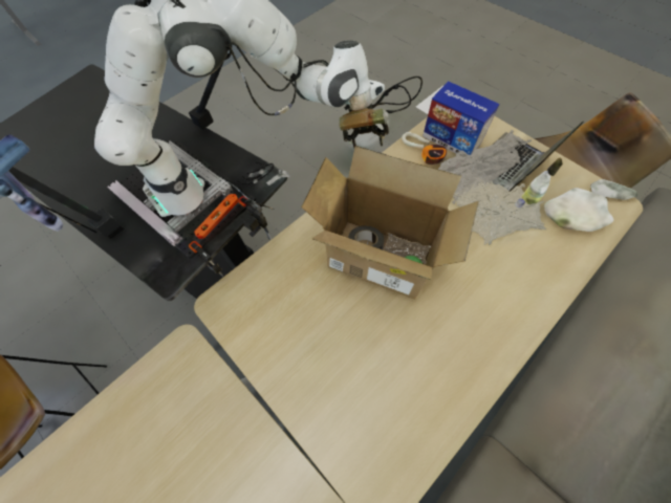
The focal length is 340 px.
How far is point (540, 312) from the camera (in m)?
1.144
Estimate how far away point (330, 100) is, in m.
0.932
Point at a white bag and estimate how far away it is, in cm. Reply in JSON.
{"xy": [587, 205], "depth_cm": 125.6}
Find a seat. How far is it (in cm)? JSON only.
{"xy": [19, 420], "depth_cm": 125.7}
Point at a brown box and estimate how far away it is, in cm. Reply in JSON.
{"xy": [391, 199], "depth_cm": 109.3}
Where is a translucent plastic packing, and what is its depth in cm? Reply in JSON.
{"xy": [495, 198], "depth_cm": 133.4}
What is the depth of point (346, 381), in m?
1.060
